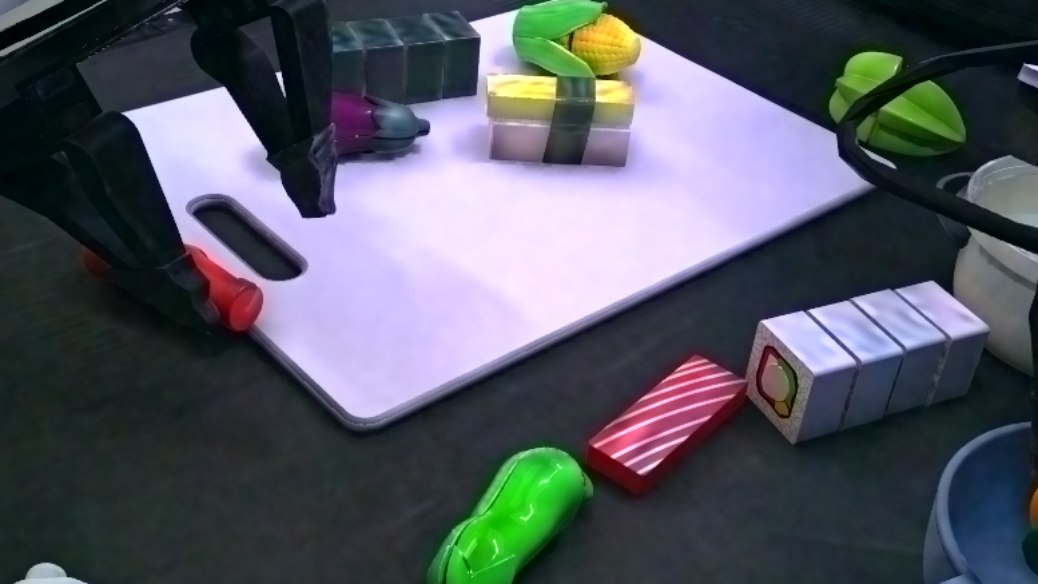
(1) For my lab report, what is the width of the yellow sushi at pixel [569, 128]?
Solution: 0.047 m
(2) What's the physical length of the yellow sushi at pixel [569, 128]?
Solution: 0.074 m
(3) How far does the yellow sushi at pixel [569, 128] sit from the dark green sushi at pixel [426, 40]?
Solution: 0.100 m
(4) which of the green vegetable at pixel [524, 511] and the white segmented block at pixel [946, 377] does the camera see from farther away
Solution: the white segmented block
